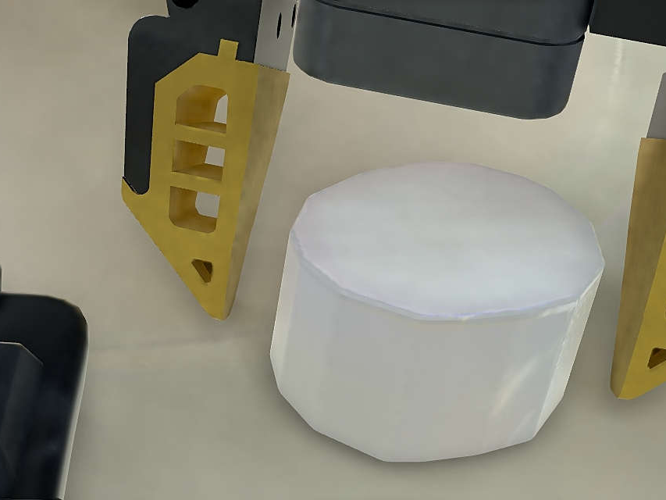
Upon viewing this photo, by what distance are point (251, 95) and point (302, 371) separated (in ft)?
0.188

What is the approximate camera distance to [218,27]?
237 mm

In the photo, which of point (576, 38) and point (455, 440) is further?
point (455, 440)

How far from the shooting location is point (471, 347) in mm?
229

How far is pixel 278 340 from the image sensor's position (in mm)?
258

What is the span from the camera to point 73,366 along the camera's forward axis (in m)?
0.229

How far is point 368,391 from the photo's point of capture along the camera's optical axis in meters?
0.239

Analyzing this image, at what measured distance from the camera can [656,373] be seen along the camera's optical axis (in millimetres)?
257

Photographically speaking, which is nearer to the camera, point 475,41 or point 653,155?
point 475,41

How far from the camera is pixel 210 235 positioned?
257 mm

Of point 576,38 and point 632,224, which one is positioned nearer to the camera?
point 576,38

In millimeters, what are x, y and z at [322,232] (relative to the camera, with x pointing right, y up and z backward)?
(-2, 4, -244)

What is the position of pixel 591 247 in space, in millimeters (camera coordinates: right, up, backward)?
(53, 1, -247)

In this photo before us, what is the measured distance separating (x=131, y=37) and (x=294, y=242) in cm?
5.2

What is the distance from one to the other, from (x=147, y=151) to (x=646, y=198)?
4.33 inches

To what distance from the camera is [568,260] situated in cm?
24.2

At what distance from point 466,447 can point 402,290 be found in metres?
0.042

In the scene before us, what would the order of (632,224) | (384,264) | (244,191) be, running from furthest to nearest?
1. (632,224)
2. (244,191)
3. (384,264)

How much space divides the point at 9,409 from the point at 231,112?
7.4 centimetres

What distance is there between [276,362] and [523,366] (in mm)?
55

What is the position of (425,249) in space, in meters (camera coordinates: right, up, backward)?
(0.018, 0.000, -0.241)

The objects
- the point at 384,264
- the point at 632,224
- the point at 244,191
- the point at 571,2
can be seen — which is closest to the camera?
the point at 571,2

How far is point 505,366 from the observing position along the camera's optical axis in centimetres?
23.5
